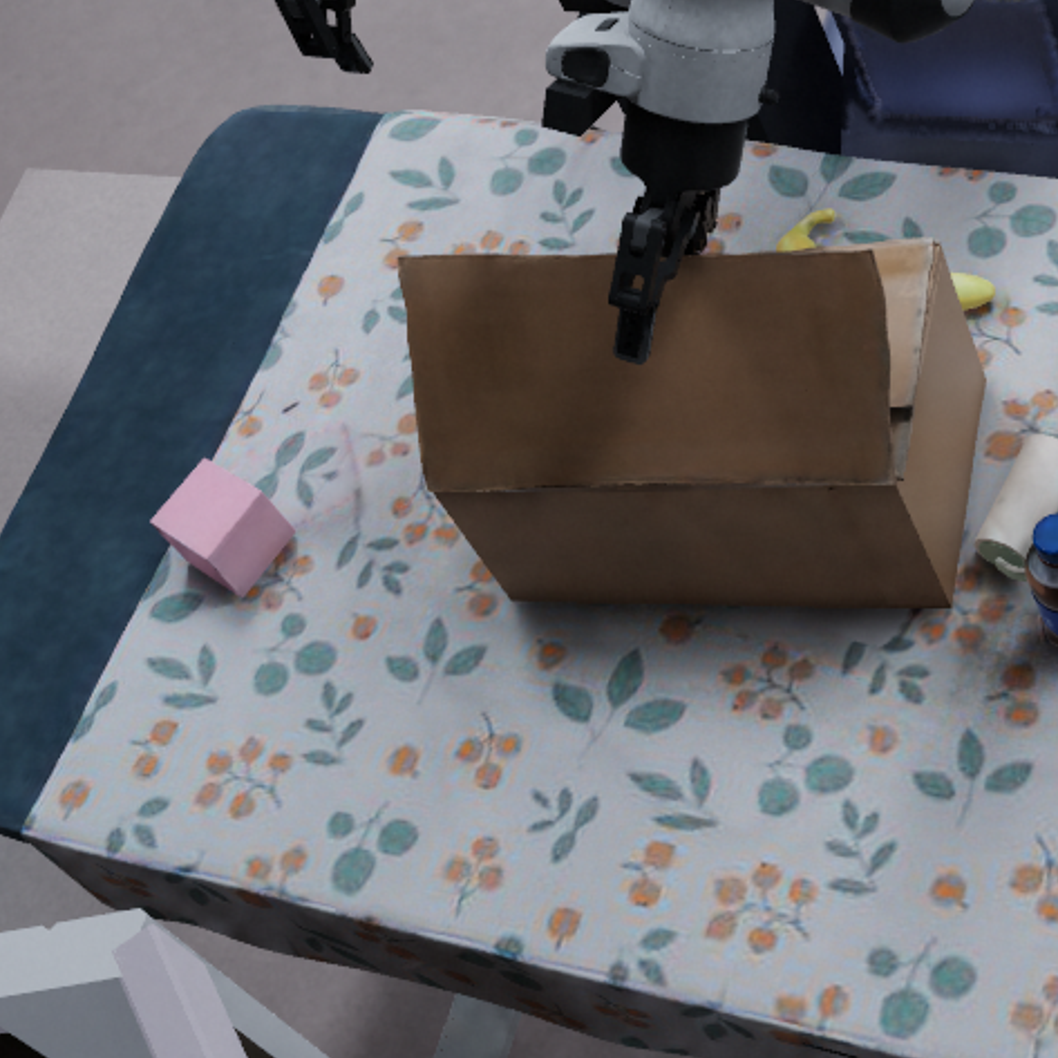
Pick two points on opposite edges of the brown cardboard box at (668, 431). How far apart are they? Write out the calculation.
True size ~ 39.8 cm
Endpoints: (418, 440), (979, 421)
Size in the image = sqrt((979 - 418)**2 + (440 - 421)**2) = 561 px
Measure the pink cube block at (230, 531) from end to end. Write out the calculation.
True size ~ 9.3 cm
Endpoints: (176, 488), (270, 563)
Size in the image = sqrt((270 - 176)**2 + (563 - 488)**2) = 120 px
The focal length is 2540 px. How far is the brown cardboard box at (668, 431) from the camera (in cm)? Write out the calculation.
Depth = focal length * true size / size in the image = 2540 * 39.8 / 561 = 180.2 cm
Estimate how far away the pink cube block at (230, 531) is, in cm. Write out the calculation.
Depth = focal length * true size / size in the image = 2540 * 9.3 / 120 = 196.8 cm
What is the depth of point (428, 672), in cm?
189.2
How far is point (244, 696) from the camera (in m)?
1.94
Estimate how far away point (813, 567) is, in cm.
176.3
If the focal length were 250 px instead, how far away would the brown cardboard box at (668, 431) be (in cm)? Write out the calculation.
Depth = focal length * true size / size in the image = 250 * 39.8 / 561 = 17.7 cm
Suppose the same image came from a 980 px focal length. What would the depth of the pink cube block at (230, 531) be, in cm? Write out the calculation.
Depth = focal length * true size / size in the image = 980 * 9.3 / 120 = 76.0 cm
